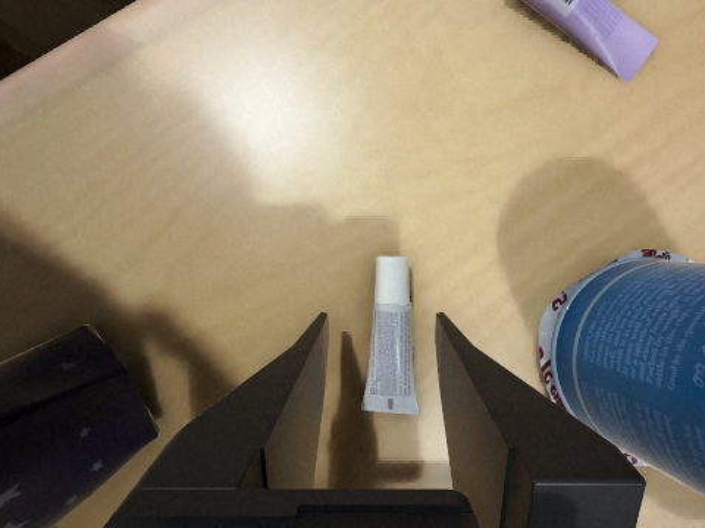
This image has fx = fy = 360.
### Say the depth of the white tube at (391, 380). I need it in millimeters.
150 mm

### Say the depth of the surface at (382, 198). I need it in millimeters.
162 mm

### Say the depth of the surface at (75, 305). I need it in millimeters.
167 mm

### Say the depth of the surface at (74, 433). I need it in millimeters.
122 mm

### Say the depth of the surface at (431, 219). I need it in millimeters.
161 mm

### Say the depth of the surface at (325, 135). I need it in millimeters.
163 mm

